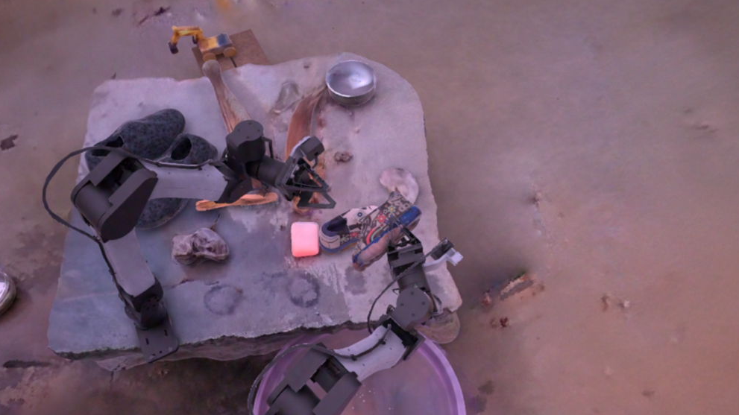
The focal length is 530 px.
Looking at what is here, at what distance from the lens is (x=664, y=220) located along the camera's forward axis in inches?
64.06

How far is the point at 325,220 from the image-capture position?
4.240 feet

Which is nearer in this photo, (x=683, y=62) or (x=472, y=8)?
(x=683, y=62)

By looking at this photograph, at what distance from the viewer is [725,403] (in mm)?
1346

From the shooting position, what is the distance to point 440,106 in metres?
1.907

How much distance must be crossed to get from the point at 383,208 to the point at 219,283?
0.435 meters

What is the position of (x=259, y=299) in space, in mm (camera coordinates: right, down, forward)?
(-243, 205, 1185)

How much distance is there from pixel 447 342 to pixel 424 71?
1040 millimetres

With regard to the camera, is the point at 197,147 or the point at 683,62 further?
the point at 683,62

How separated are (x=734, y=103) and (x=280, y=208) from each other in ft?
5.371

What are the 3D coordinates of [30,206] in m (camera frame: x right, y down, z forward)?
(-1.093, -0.002, 1.720)

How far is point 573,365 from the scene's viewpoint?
1.404m

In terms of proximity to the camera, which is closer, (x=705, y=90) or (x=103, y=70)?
(x=705, y=90)

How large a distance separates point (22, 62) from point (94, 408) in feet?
4.721

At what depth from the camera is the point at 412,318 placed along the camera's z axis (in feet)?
2.974

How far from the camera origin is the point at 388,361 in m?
0.927

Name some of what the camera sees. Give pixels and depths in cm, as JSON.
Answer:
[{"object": "pink soap bar", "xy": [300, 243], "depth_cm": 122.9}, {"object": "toy excavator", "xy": [222, 42], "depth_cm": 181.2}, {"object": "small metal bowl", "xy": [351, 78], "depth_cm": 153.8}]

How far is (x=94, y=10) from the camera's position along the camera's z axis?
7.316 ft
